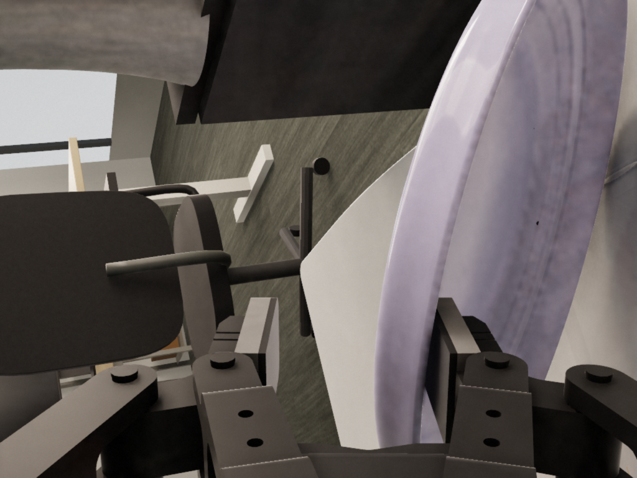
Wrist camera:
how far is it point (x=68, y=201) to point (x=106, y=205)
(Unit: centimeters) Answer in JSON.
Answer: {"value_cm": 9.9}
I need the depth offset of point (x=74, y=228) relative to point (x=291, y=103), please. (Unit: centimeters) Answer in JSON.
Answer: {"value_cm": 145.5}
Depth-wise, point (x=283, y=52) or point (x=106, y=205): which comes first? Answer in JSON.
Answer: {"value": "point (x=283, y=52)"}
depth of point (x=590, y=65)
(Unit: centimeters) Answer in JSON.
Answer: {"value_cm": 29.7}
